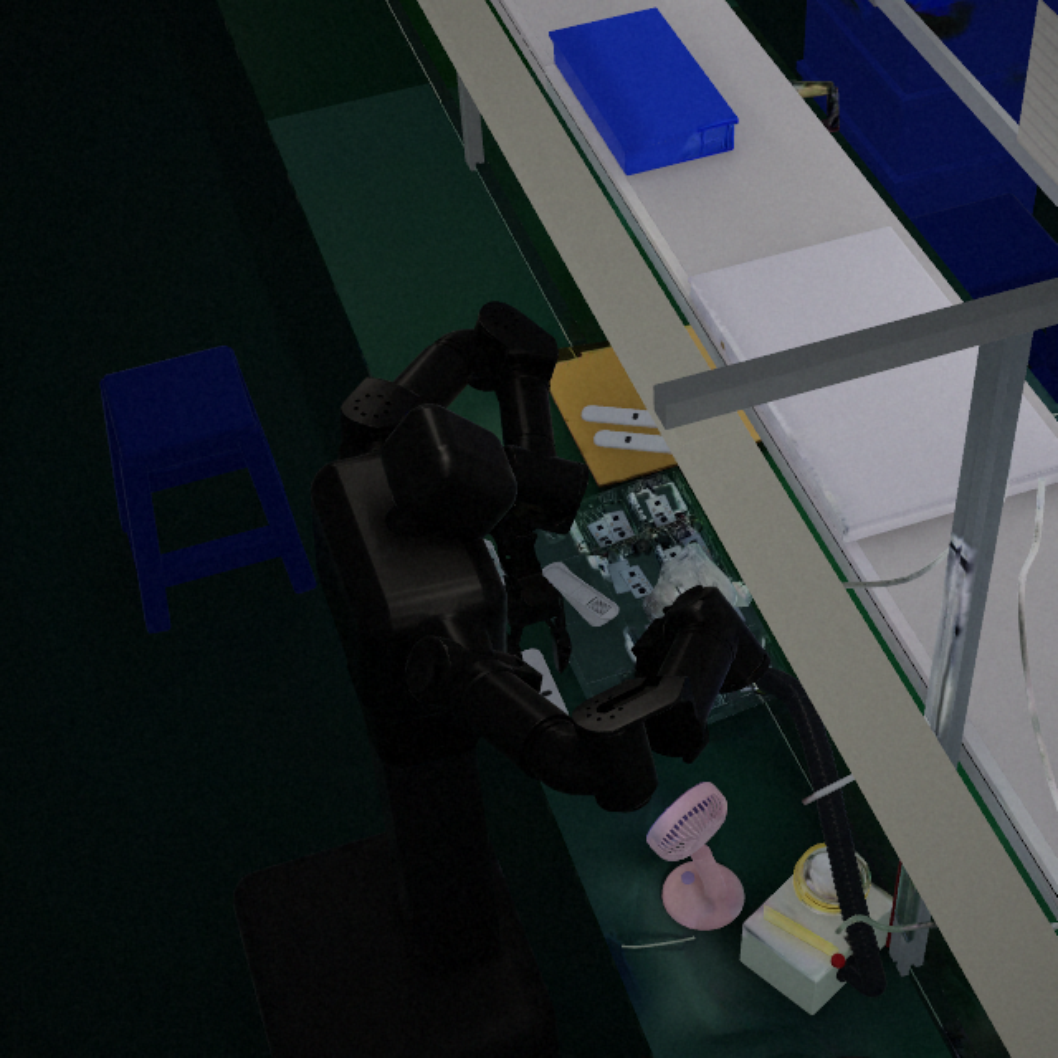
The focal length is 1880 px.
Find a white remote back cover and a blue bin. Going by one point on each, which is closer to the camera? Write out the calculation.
White remote back cover: at (635, 419), depth ≈ 324.8 cm
Blue bin: at (673, 108), depth ≈ 294.8 cm
Comparison: 294.8 < 324.8
Closer to the camera: blue bin
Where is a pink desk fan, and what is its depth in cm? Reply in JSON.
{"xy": [721, 898], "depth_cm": 257.5}
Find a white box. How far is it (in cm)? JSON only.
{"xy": [795, 959], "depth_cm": 241.5}
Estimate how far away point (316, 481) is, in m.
2.550
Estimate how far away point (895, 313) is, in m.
2.620
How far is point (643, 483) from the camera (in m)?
3.121
